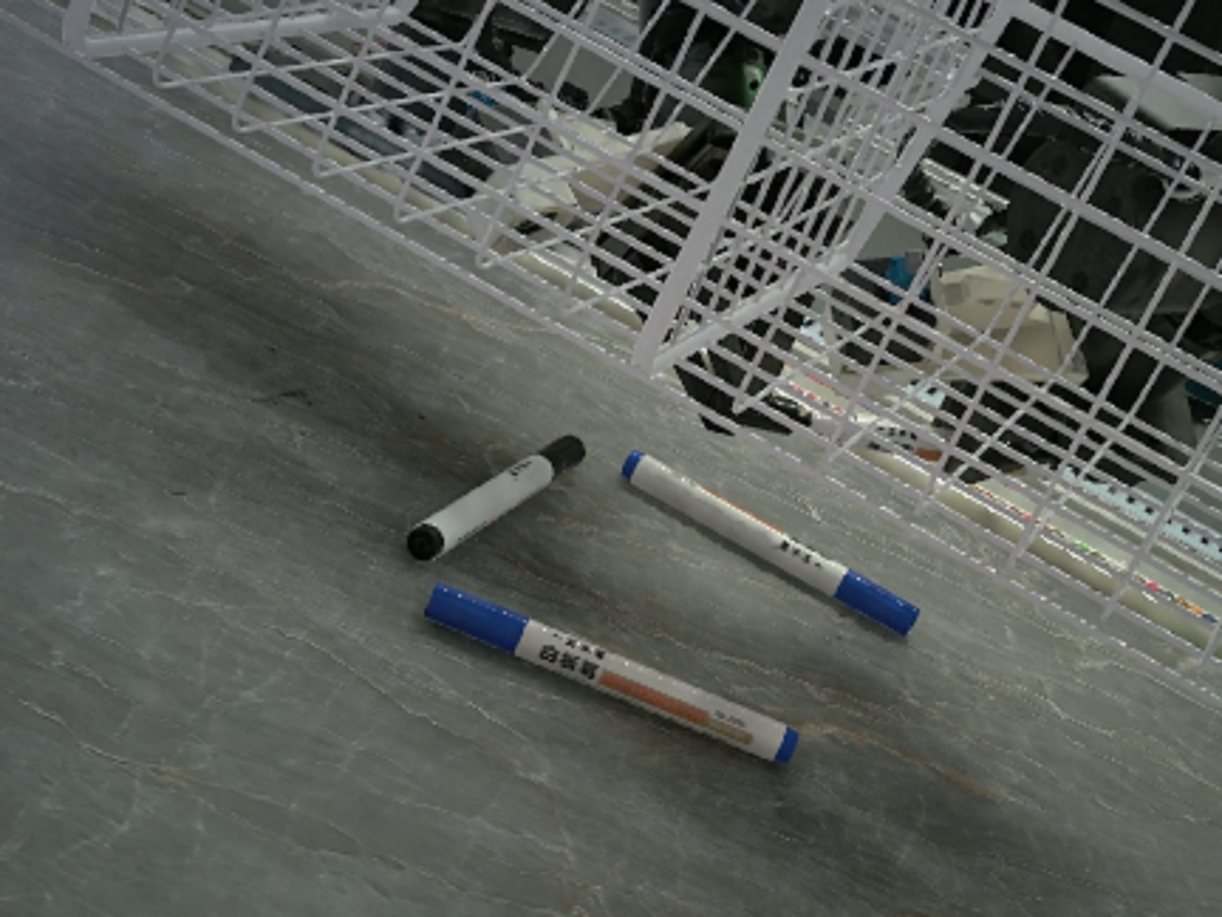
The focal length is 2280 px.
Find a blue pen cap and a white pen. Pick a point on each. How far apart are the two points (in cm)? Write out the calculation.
Blue pen cap: pixel (479, 615), depth ≈ 78.5 cm
White pen: pixel (787, 547), depth ≈ 93.9 cm
Gap across the image ≈ 11.1 cm
Depth gap = 93.9 - 78.5 = 15.4 cm
Distance = √(gap across the image² + depth gap²) = √(11.1² + 15.4²) = 19.0 cm
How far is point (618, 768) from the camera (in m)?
0.759
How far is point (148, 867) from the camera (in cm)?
61.6
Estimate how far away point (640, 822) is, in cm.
73.7
